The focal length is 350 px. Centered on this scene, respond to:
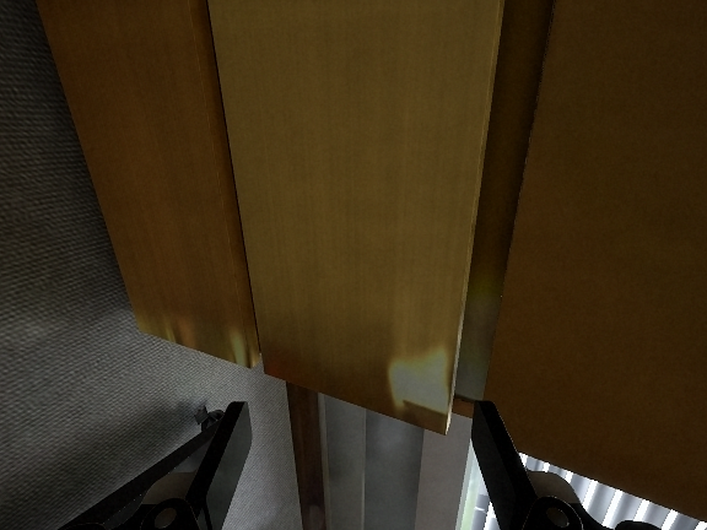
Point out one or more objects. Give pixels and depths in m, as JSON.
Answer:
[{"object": "drawer", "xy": [389, 244], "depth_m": 0.256}]

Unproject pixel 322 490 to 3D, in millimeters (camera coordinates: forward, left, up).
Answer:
(1252, 111, -802)

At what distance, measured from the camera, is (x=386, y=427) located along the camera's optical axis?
1.036 metres

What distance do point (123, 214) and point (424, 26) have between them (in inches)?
14.52

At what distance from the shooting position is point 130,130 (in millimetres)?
342

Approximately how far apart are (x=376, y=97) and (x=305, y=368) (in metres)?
0.256

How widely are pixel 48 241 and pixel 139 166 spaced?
0.178 meters

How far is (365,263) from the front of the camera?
27.3 centimetres

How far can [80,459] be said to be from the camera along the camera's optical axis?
498 millimetres

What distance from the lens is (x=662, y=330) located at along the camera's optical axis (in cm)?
19.5

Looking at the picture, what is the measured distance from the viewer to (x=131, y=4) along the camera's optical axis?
0.934 feet

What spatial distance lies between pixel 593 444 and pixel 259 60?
356 millimetres

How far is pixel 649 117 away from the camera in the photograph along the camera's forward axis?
16.6 cm

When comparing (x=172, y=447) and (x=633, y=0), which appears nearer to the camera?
(x=633, y=0)

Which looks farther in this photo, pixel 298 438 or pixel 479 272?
pixel 298 438

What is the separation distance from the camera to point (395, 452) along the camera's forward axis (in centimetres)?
104.9

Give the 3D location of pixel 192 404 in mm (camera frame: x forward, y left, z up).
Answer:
(657, 298, -258)

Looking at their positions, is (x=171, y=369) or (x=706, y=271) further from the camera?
(x=171, y=369)
